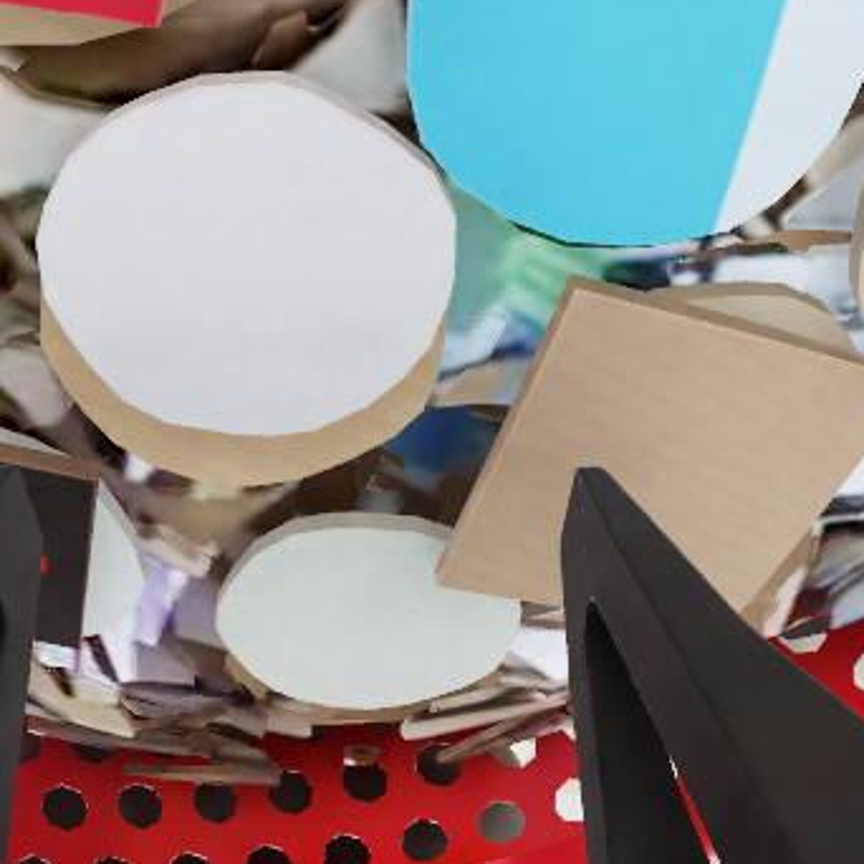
Grasp planning: width of the plain white cardboard disc seen at <236, 190>, in inches?
=> Looks like 2.1 in.
The plain white cardboard disc seen at <236, 190> — depth, in inches?
=> I'd say 4.4 in.
distance from camera to the blue cardboard disc seen at <569, 39>, in inches?
=> Maybe 3.9 in.
Tell me the distance between the blue cardboard disc seen at <569, 39> and the plain white cardboard disc seen at <236, 190>. In inches, please.
=> roughly 1.7 in
